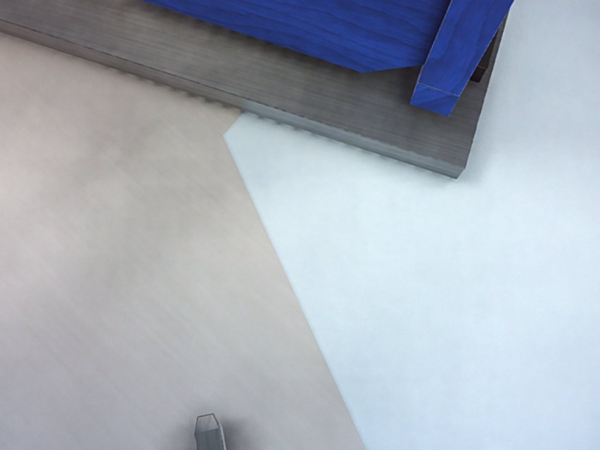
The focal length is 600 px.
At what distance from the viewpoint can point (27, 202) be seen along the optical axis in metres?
0.183

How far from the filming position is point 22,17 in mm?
190

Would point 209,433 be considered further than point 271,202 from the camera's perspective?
No

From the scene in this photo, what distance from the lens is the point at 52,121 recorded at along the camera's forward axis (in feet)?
0.627

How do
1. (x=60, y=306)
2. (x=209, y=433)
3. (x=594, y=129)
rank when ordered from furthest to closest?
(x=594, y=129) > (x=60, y=306) > (x=209, y=433)

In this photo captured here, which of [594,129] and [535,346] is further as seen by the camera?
[594,129]

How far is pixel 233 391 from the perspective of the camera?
0.168 metres

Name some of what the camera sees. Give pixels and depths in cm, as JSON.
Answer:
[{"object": "blue plate", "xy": [439, 100], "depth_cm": 16.8}]

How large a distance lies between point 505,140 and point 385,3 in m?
0.072

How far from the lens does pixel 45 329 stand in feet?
0.563

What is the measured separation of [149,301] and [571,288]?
12.6cm

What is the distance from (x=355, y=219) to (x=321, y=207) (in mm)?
11

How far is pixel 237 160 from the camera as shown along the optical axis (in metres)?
0.189

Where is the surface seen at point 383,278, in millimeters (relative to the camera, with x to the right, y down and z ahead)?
(25, 16, 179)

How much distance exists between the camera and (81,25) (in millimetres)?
190

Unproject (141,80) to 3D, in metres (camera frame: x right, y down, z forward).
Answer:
(-0.052, -0.048, 0.197)

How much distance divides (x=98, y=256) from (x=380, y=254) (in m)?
0.085

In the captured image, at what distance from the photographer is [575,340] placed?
0.176 m
